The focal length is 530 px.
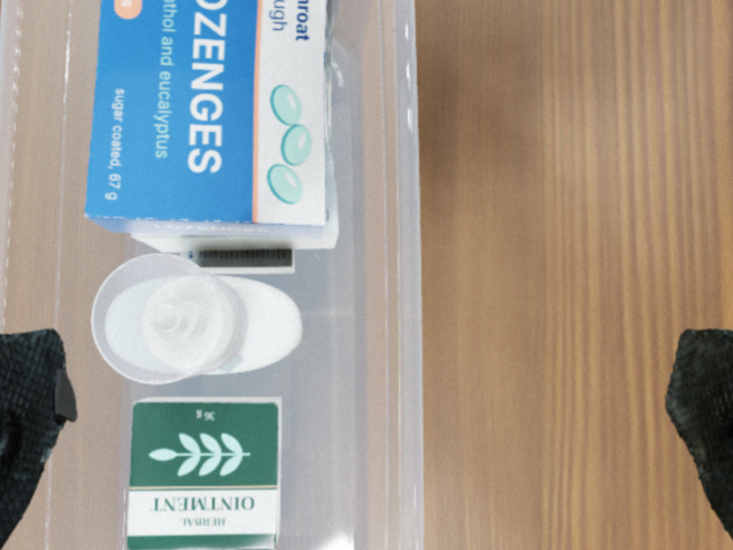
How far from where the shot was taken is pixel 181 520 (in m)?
0.221

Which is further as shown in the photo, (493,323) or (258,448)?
(493,323)

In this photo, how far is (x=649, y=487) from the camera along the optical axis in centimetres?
26.7

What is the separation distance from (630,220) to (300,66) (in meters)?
0.194

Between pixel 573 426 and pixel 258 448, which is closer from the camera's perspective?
pixel 258 448

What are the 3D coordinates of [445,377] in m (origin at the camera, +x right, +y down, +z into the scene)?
(0.039, 0.051, 0.264)

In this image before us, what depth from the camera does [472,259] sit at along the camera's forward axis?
27.3cm

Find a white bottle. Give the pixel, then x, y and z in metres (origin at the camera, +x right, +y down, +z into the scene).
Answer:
(272, 321), at (-0.030, 0.015, 0.163)

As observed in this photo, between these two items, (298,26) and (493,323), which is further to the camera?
(493,323)

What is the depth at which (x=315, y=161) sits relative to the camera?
184 mm

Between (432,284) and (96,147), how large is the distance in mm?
164

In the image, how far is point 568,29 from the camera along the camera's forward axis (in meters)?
0.295

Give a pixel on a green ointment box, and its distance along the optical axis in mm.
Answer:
(192, 475), 223 mm

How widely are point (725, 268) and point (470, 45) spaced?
17.9cm

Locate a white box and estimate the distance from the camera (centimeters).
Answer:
[256, 262], 23.6 centimeters

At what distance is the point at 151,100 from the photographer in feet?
0.588

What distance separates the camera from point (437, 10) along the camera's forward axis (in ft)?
0.948

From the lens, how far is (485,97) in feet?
0.936

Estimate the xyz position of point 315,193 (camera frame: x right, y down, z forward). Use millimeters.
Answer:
(-18, -28, 182)

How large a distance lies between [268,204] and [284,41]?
58mm
